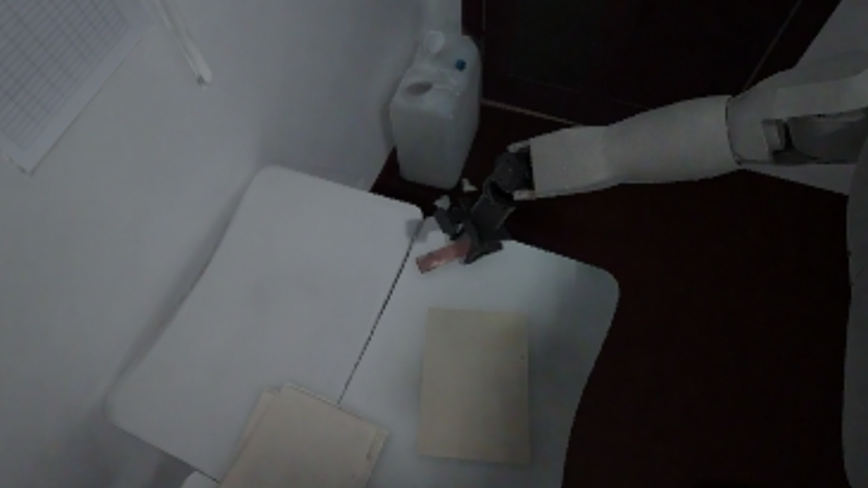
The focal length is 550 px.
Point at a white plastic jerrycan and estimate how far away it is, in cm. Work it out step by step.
Location: (441, 151)
Edge pixels: (417, 182), (454, 33)
Span in pixels = √((454 - 417)² + (182 - 33)²) = 154 px
Actual span ≈ 51.5 cm
Distance = focal length × actual span / span in pixels = 550 × 51.5 / 154 = 183.9 cm
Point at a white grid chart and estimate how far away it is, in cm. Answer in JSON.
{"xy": [39, 5], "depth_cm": 67.3}
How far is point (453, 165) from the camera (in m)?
1.863
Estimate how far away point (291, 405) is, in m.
0.940
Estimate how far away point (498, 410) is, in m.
0.919
